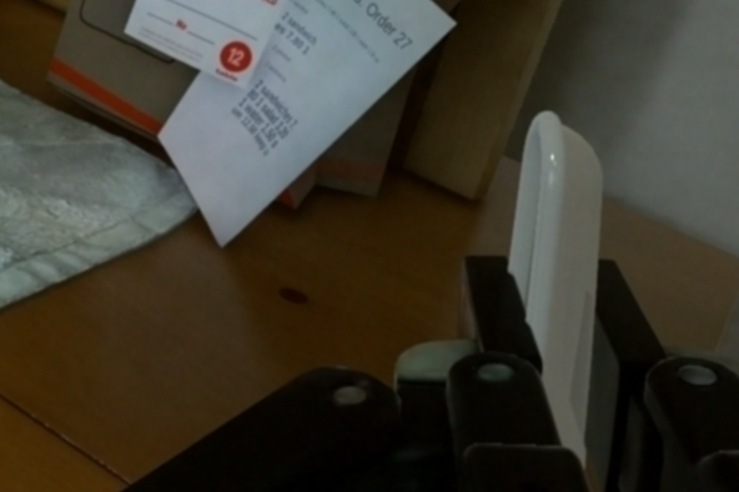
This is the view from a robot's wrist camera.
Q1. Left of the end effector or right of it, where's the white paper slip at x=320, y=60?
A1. Left

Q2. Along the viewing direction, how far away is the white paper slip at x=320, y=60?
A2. ~41 cm

